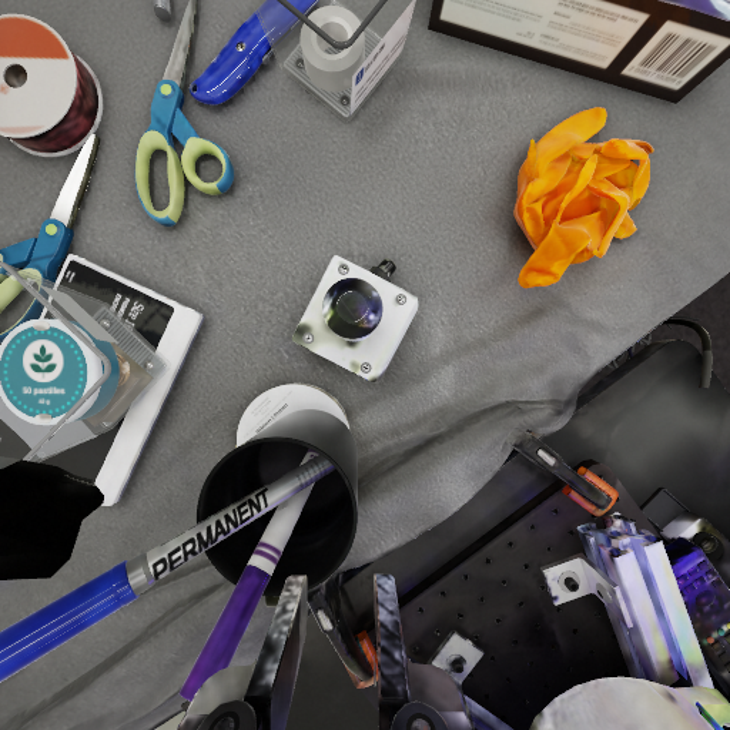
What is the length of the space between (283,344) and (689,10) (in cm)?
39.9

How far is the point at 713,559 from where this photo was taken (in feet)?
0.851

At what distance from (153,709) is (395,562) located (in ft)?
0.863

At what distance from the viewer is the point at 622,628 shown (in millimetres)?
245

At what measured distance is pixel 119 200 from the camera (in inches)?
10.46

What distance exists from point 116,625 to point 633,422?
52.6cm

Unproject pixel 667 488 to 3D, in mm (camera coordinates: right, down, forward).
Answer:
(289, 118, 273)

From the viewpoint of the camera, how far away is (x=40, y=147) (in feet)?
0.835

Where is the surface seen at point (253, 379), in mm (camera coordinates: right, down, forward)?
(-106, 14, 271)

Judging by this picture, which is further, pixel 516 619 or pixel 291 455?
pixel 516 619

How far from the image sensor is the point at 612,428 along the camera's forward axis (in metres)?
0.272

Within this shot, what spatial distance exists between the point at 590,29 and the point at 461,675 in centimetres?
56.1

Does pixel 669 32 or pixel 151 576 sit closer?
pixel 151 576

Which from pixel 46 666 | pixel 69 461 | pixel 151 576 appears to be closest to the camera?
pixel 151 576

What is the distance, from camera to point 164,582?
26.9 centimetres

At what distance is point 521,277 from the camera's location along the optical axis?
221mm

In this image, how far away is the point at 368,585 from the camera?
0.273 metres
